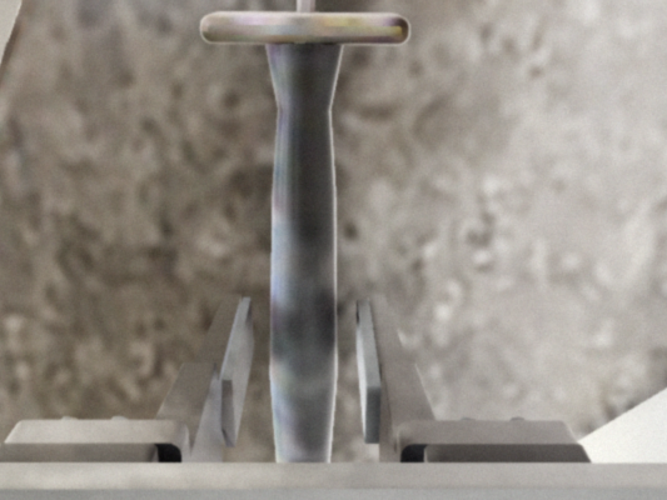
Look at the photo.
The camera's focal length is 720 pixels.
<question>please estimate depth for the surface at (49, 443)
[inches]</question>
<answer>4.1in.</answer>
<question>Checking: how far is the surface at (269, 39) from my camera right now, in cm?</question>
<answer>14.8cm.</answer>
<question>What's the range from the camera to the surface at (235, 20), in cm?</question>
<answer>14.7cm.</answer>
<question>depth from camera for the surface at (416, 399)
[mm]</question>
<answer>129mm.</answer>
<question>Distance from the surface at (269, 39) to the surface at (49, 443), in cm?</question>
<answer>8.9cm.</answer>
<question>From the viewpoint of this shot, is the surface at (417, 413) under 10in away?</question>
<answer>Yes.</answer>
